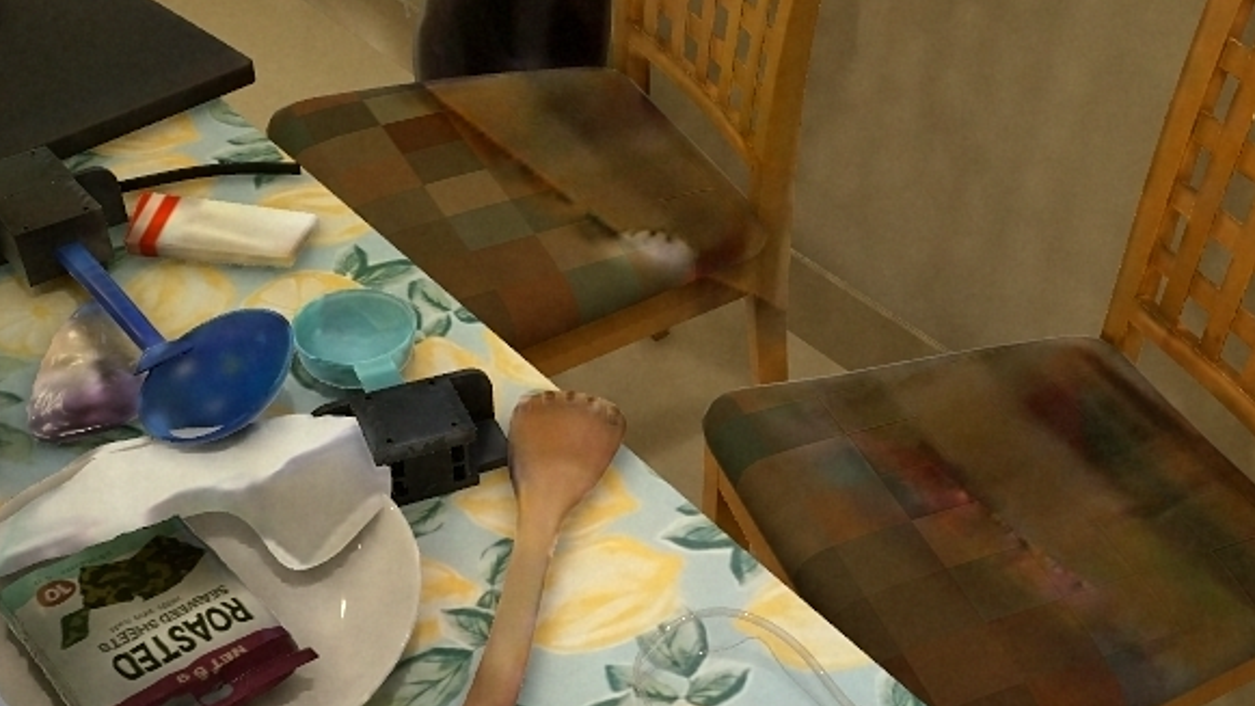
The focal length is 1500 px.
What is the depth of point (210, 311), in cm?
88.7
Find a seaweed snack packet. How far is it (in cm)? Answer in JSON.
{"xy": [124, 648], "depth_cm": 65.3}
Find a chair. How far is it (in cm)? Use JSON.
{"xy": [1074, 486], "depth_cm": 127.8}
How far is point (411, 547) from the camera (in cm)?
72.5
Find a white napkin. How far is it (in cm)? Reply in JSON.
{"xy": [292, 458], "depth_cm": 74.3}
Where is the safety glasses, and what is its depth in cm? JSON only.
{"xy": [685, 633], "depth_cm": 71.4}
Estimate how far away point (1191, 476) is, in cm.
130.1
